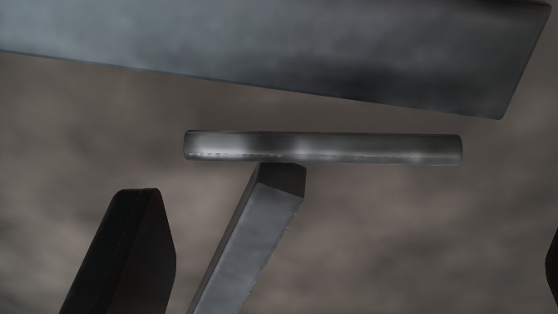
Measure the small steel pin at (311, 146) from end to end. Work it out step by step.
Real size ≈ 5.5 cm
Endpoints: (183, 144), (463, 150)
Apparent size = √((463 - 183)² + (150 - 144)²) = 280 px
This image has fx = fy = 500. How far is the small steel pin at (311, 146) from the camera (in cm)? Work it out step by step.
Depth = focal length × real size / apparent size = 500 × 5.5 / 280 = 9.8 cm
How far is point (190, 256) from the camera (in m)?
0.131
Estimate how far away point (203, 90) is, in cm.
10.0
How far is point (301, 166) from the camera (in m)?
0.109
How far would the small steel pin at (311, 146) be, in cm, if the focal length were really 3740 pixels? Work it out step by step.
Depth = focal length × real size / apparent size = 3740 × 5.5 / 280 = 73.5 cm
